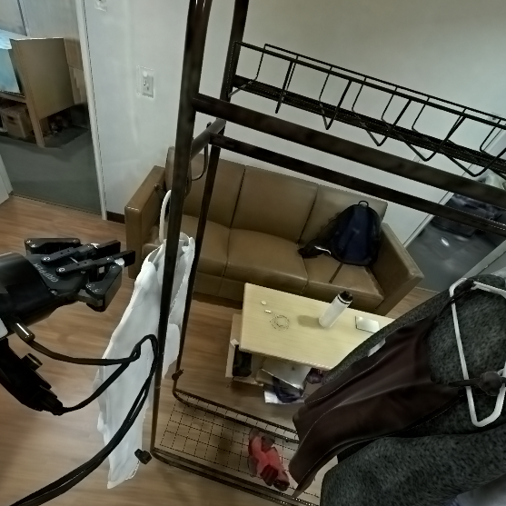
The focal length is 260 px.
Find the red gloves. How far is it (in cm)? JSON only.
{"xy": [262, 455], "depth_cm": 124.1}
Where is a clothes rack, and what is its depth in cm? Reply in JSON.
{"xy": [401, 164], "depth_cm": 27.0}
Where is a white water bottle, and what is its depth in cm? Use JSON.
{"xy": [342, 304], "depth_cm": 140.5}
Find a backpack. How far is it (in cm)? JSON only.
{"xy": [347, 241], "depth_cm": 198.6}
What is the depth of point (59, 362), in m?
1.55
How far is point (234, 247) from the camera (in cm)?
194.9
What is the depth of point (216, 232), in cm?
205.2
